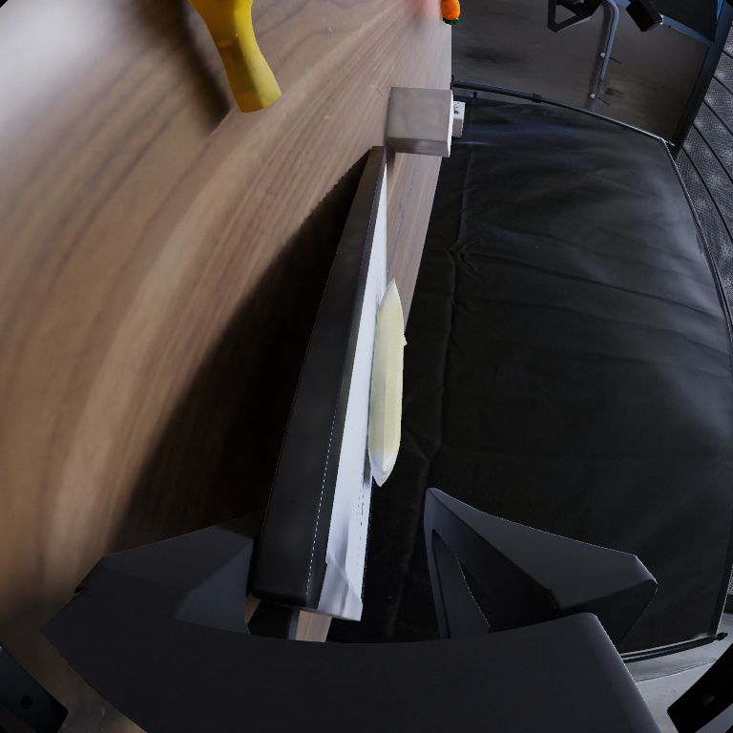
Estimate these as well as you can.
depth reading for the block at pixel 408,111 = 249 millimeters
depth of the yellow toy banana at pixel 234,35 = 56 millimeters
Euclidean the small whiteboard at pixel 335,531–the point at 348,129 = 212 millimeters
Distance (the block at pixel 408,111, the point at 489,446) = 516 millimeters
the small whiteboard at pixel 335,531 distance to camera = 86 millimeters
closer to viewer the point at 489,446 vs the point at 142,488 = The point at 142,488
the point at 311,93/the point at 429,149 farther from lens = The point at 429,149
